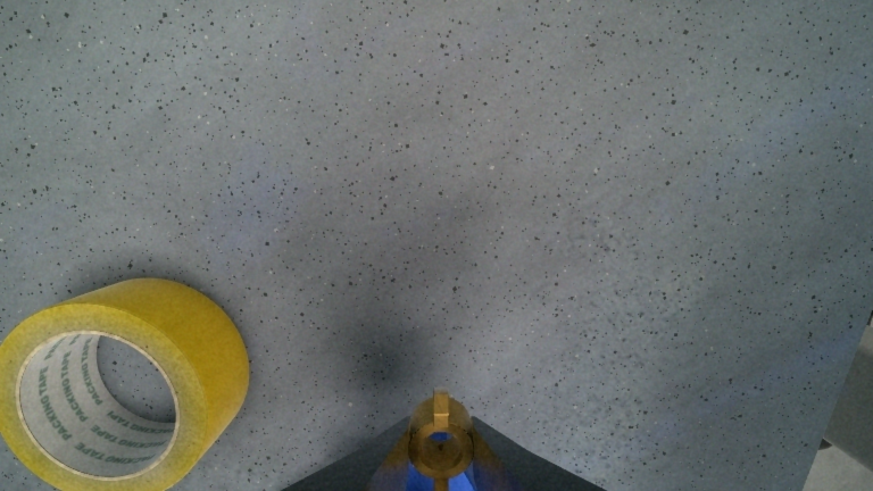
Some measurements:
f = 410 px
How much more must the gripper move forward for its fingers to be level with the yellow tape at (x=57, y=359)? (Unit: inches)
2.6 in
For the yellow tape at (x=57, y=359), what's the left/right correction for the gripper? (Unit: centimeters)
left: 20.1 cm
